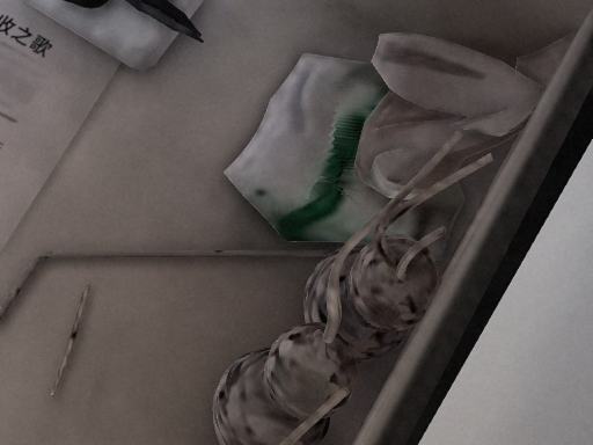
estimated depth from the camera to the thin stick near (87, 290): 0.828 meters.
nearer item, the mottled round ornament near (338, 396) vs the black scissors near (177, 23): The mottled round ornament.
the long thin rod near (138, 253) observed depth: 0.838 meters.
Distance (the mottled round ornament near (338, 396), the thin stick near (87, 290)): 0.261 meters.
